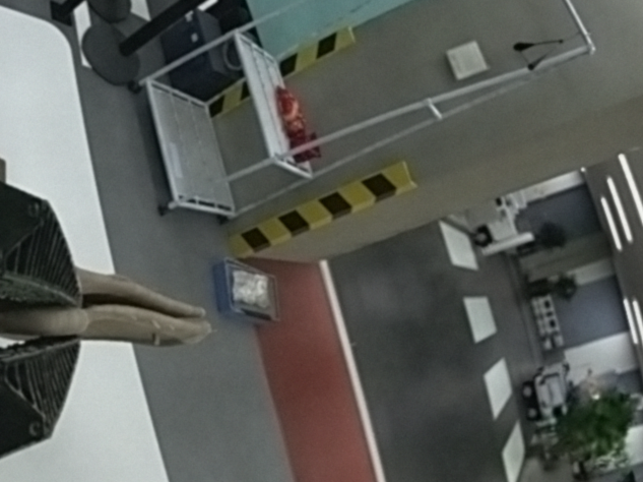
Prompt: From where this photo was taken, how far away is the rack located at (x=184, y=162)? Roughly is fine. Tell me briefly.
Response: From where the picture was taken, the rack located at (x=184, y=162) is about 2.1m away.

Prompt: What's the depth to the blue bin located at (x=235, y=295)? Roughly is fine. Tell me briefly.
Response: In camera coordinates, the blue bin located at (x=235, y=295) has a depth of 2.1m.

Prompt: How distant is the rack located at (x=184, y=162) from point (x=179, y=419)? Roughly is fine. Tell me briefly.
Response: The estimated distance from the rack located at (x=184, y=162) to point (x=179, y=419) is 1.0m.

Prompt: Does the camera see point (x=174, y=258) at a greater distance than point (x=179, y=419)? Reply YES or NO.
Response: YES.

Prompt: I want to know how far point (x=208, y=344) is from the camera. Roughly is fine. Tell me briefly.
Response: Point (x=208, y=344) lies at roughly 2.0m from the camera.

